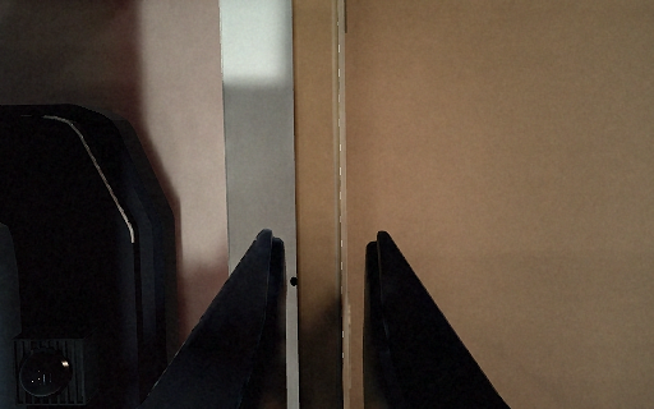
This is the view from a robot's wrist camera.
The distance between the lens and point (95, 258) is eighty centimetres.
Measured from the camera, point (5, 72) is ninety-two centimetres away.
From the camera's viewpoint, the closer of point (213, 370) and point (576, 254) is point (213, 370).
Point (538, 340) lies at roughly sixteen centimetres from the camera.
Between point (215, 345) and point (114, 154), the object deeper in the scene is point (114, 154).
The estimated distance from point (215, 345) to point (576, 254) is ten centimetres.
